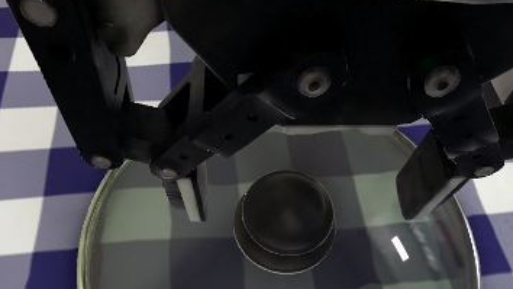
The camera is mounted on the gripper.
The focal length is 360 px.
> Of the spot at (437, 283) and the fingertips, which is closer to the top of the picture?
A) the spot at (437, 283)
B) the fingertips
B)
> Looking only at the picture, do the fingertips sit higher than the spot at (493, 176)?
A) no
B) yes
A)
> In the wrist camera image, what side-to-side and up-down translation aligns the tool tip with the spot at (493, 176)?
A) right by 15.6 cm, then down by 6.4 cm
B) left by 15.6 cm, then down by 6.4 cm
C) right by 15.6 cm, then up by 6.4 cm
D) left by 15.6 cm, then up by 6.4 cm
C)
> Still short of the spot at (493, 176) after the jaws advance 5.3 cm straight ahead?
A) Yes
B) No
A)
